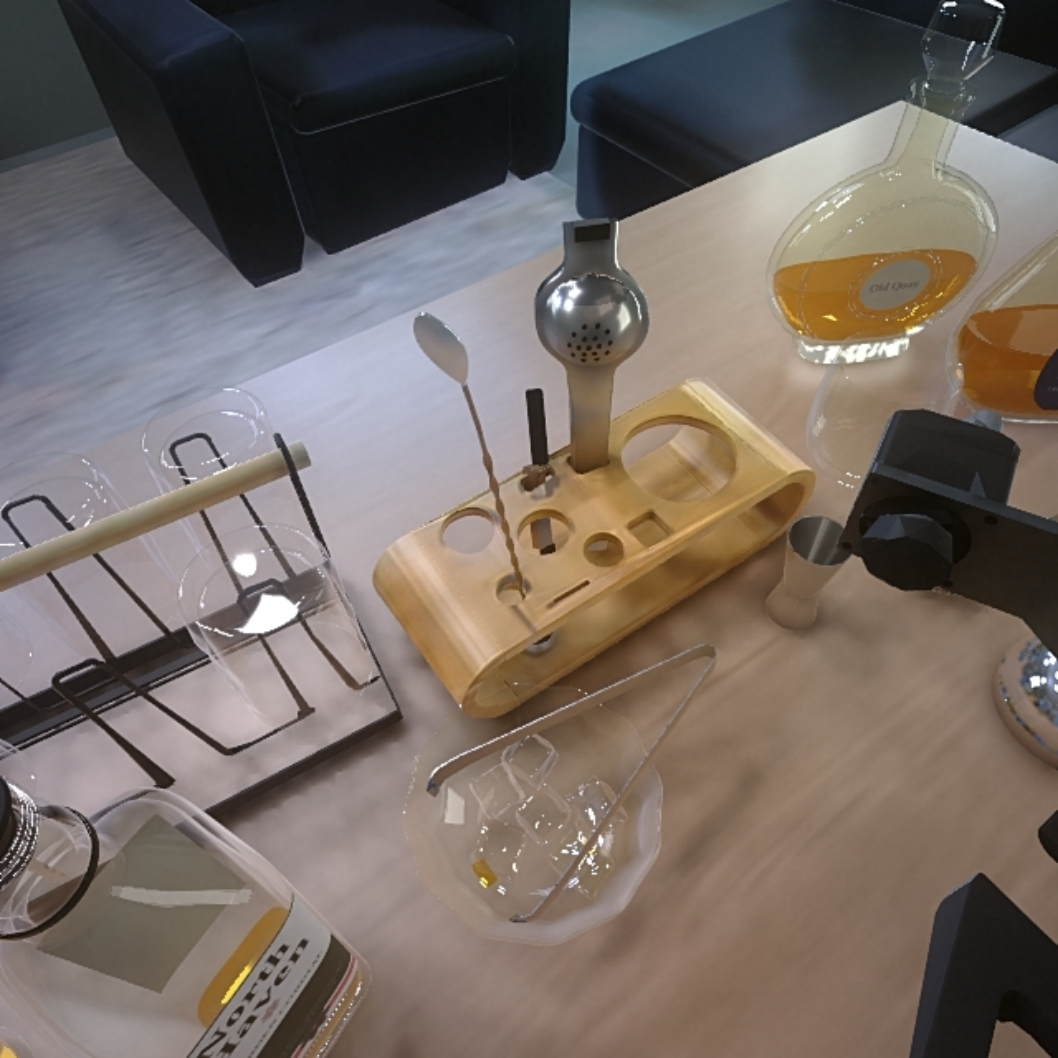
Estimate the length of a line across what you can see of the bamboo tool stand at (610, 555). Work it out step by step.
Physical span ≈ 12.1 cm
Edge pixels: (549, 459), (650, 619)
Span in the image = √((650 − 549)² + (619 − 459)²) = 189 px
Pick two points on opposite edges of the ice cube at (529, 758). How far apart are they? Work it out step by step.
Physical span ≈ 2.4 cm
Edge pixels: (517, 775), (544, 739)
Span in the image = √((544 − 517)² + (775 − 739)²) = 45 px
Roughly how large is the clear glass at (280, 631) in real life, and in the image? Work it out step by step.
Physical span ≈ 10.4 cm
Edge pixels: (225, 534), (332, 721)
Span in the image = √((332 − 225)² + (721 − 534)²) = 215 px
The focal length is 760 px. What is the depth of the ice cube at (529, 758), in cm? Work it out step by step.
Depth = focal length × physical span ÷ span in the image = 760 × 2.4 ÷ 45 = 40.5 cm
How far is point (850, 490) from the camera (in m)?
0.56
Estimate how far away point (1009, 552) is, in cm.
14.6
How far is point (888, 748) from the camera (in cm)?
43.6
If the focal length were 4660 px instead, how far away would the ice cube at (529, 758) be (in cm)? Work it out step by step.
Depth = focal length × physical span ÷ span in the image = 4660 × 2.4 ÷ 45 = 248.5 cm
